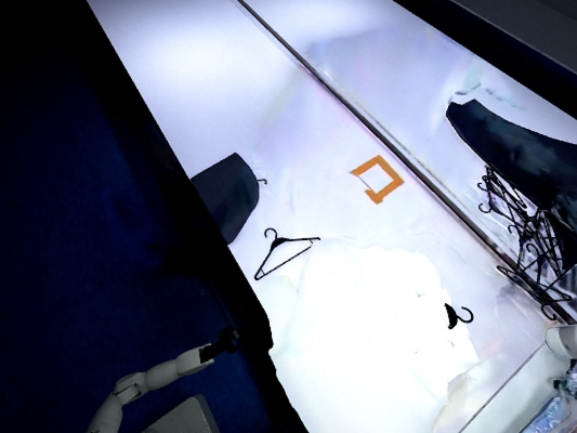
Distance between the black hanger at pixel x=274, y=246 and the blue plastic packet at pixel x=558, y=411 please
Answer: Approximately 1.48m.
Can I get the width of the dark garment at pixel x=237, y=197?
Answer: Approximately 0.40m.
Give me the range from the camera to the white tub at pixel x=558, y=340.
Answer: Approximately 1.28m.
